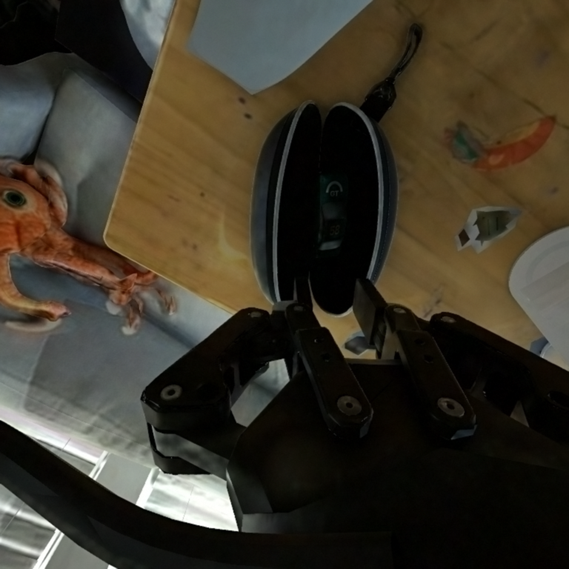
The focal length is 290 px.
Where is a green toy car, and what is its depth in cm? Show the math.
Position in the image: (326, 197)
Opposite edges: (327, 257), (331, 171)
Size in pixels = √((331 - 327)² + (257 - 171)²) = 86 px
Real size ≈ 7.0 cm
Distance from the camera = focal length · real size / size in pixels = 290 · 7.0 / 86 = 23.6 cm
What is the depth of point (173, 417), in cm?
7.5
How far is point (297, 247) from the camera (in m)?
0.267
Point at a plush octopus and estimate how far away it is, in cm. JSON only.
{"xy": [41, 244], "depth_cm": 75.8}
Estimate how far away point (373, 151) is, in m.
0.211
